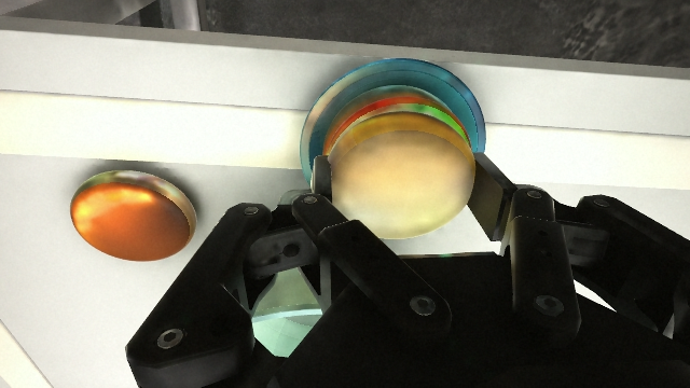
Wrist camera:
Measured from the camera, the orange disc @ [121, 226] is 0.219 m away.
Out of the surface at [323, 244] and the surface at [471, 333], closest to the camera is the surface at [471, 333].
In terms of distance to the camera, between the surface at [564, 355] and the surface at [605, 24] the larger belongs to the surface at [605, 24].
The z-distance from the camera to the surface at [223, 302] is 0.082 m.
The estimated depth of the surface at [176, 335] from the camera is 0.074 m.
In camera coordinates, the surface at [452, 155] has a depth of 0.147 m.
